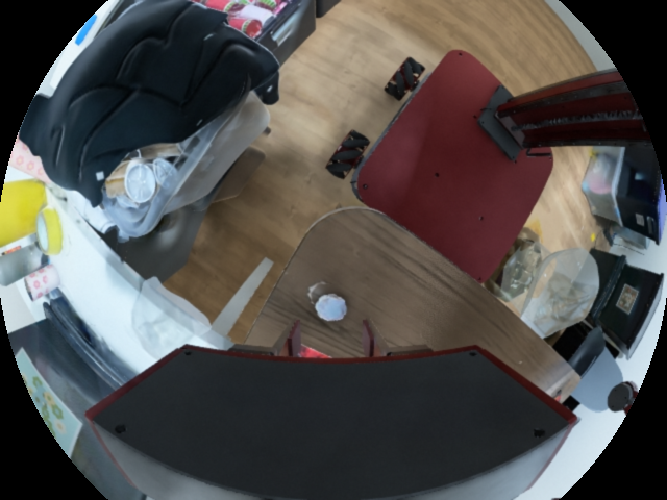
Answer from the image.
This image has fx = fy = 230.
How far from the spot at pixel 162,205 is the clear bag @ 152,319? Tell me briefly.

18.1 centimetres

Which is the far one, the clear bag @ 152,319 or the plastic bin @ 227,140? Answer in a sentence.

My answer is the plastic bin.

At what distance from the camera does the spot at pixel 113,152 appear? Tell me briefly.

Depth: 21.8 centimetres.

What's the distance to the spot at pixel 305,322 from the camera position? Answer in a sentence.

I'd say 21.5 centimetres.

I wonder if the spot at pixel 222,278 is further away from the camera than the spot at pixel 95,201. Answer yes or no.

Yes.

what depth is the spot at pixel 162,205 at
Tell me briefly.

Roughly 30.4 centimetres.

